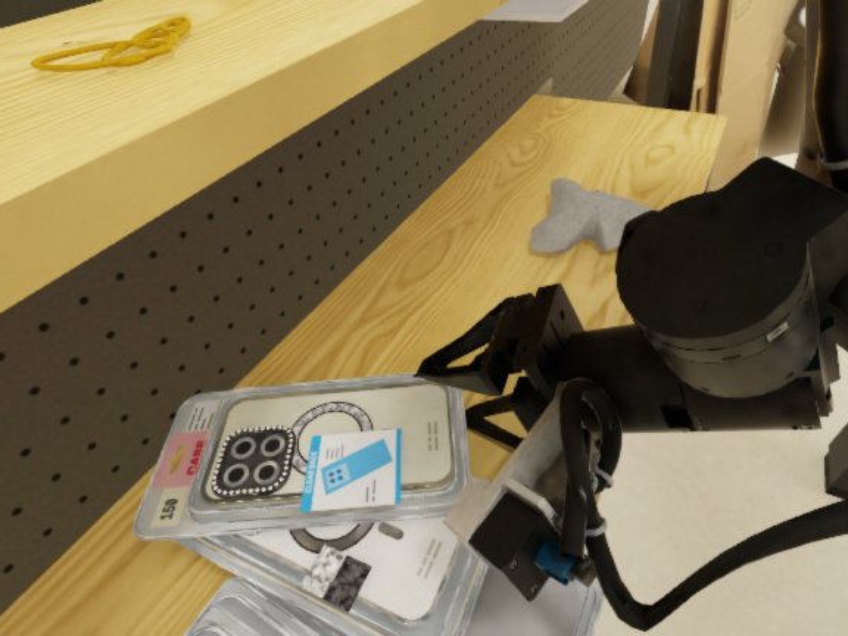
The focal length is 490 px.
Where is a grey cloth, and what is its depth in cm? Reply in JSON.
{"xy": [561, 227], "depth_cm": 49.3}
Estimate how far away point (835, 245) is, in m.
0.155
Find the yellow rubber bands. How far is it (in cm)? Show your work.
Position in the image: (147, 41)
Endpoints: (50, 71), (188, 31)
Size in the image = √((188 - 50)² + (71 - 31)²) = 144 px
Real size ≈ 4.1 cm
Distance = focal length × real size / size in the image = 490 × 4.1 / 144 = 14.0 cm
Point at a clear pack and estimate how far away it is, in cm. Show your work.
Position in the image: (270, 485)
Endpoints: (154, 467), (468, 441)
Size in the image = √((468 - 154)² + (467 - 441)²) = 315 px
Real size ≈ 20.5 cm
Distance = focal length × real size / size in the image = 490 × 20.5 / 315 = 31.9 cm
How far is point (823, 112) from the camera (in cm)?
14.4
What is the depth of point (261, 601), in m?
0.271
